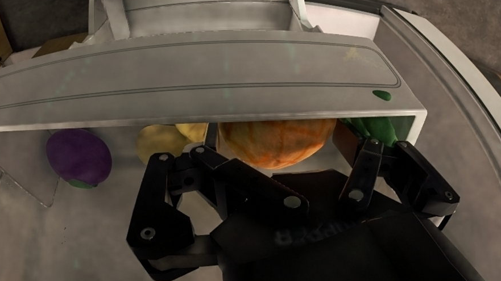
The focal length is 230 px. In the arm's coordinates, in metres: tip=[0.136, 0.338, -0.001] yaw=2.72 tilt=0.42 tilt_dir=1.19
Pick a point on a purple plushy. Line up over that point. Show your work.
Purple plushy: pixel (74, 158)
Spot straight below the gripper: (267, 87)
Offset right in the picture ≈ -0.194 m
Offset up in the picture ≈ -0.035 m
Picture right, in the arm's axes = (cos(yaw), sin(yaw)) = (cos(2.72), sin(2.72)) = (-0.912, 0.409)
Picture up, in the arm's axes = (-sin(yaw), cos(yaw)) = (-0.409, -0.912)
Move = offset right * picture right + offset up * picture up = -0.194 * (-0.912, 0.409) + (-0.035) * (-0.409, -0.912) = (0.191, -0.047) m
New position = tip + move = (0.136, 0.338) + (0.191, -0.047) = (0.327, 0.291) m
Length of the move = sqrt(0.191^2 + (-0.047)^2) = 0.197 m
Lined up before the move (within 0.02 m)? 0.197 >= 0.02, so no
